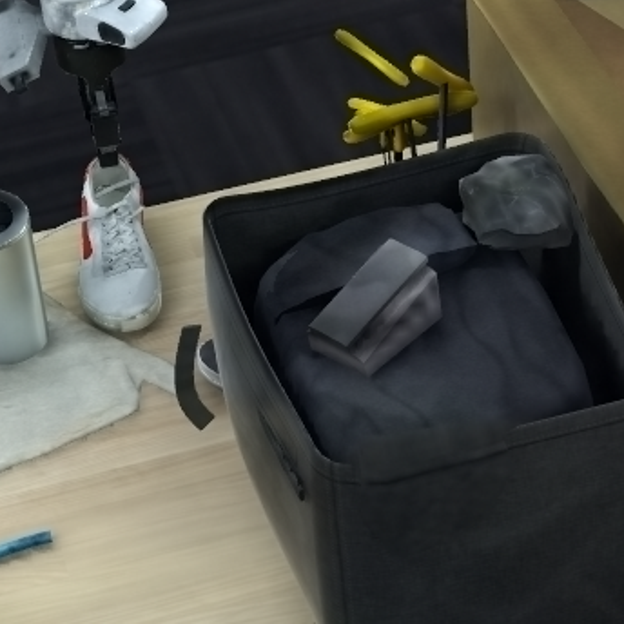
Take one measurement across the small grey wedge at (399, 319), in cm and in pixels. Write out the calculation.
Actual size ≈ 10.7 cm
Endpoints: (330, 357), (438, 298)
Size in pixels = √((438 - 330)² + (357 - 298)²) = 123 px
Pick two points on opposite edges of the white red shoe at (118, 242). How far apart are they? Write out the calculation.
Actual size ≈ 7.3 cm
Endpoints: (81, 249), (146, 238)
Size in pixels = √((146 - 81)² + (249 - 238)²) = 66 px
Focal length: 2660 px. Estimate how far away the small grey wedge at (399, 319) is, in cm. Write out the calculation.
Distance from the camera = focal length · actual size / size in pixels = 2660 · 10.7 / 123 = 231.4 cm
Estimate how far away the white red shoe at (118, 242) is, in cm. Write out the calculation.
Distance from the camera = focal length · actual size / size in pixels = 2660 · 7.3 / 66 = 294.2 cm
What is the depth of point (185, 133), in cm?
451.3
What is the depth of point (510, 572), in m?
2.239
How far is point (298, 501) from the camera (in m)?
2.259
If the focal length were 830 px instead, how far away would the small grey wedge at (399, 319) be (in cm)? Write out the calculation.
Distance from the camera = focal length · actual size / size in pixels = 830 · 10.7 / 123 = 72.2 cm
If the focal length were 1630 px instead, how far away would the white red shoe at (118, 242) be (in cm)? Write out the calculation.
Distance from the camera = focal length · actual size / size in pixels = 1630 · 7.3 / 66 = 180.3 cm
